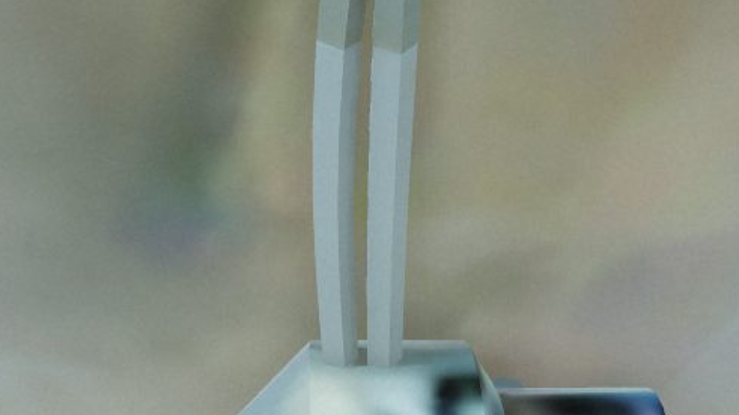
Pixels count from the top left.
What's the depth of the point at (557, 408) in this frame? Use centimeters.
Its depth is about 9.4 cm.
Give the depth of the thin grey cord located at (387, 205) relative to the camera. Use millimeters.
Approximately 78 mm.
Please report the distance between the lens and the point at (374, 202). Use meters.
I'd say 0.079 m.
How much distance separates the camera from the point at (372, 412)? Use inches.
It's roughly 3.4 in from the lens.
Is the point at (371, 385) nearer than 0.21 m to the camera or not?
yep
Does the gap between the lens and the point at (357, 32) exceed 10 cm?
nope
